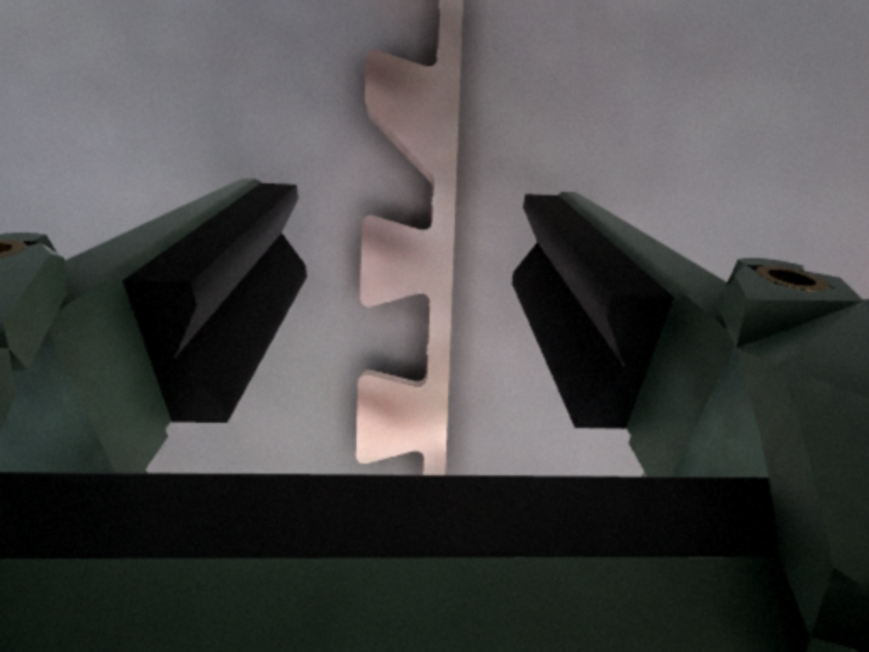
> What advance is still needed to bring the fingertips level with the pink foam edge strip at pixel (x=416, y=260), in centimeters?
2 centimeters.
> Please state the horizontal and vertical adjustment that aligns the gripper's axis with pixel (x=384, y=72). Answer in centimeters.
Left by 1 centimeter; up by 3 centimeters.
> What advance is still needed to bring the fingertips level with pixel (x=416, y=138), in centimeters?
4 centimeters.
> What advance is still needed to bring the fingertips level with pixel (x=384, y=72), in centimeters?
5 centimeters.
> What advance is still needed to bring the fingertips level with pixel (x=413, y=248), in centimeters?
2 centimeters.
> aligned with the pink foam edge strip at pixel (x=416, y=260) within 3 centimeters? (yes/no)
Yes.
